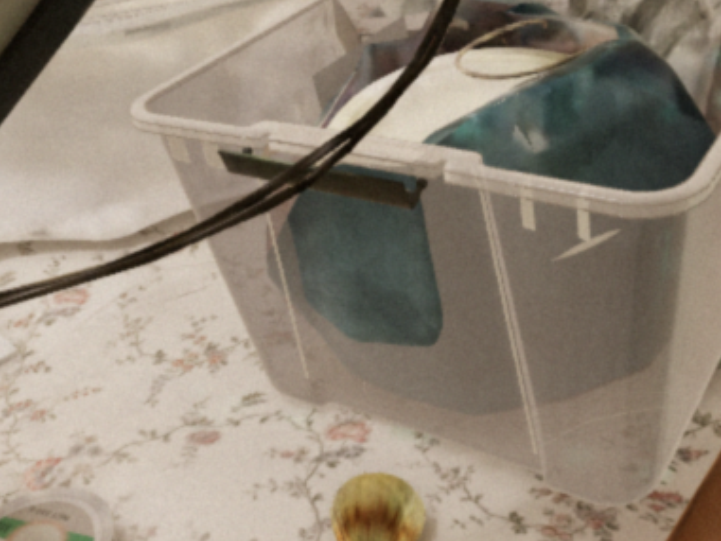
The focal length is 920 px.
What's the spatial distance between the clear plastic tote near 553,369 and the point at 65,267? -> 0.585 meters
What's the depth to the clear plastic tote near 553,369? -> 0.543 meters
Find the distance between the point at 159,290 and the camera. -> 0.893 meters
Please compute the straight-line distance between the point at 150,443 and the point at 689,84. -> 0.500 meters
Which one's further back, the point at 65,267 or the point at 150,443? -> The point at 65,267
Estimate depth: the point at 598,74. -> 0.569 meters
Tell me whether the point at 689,84 is closer to the camera than the point at 44,311. Write 1 for yes and 0 for no. -> 1
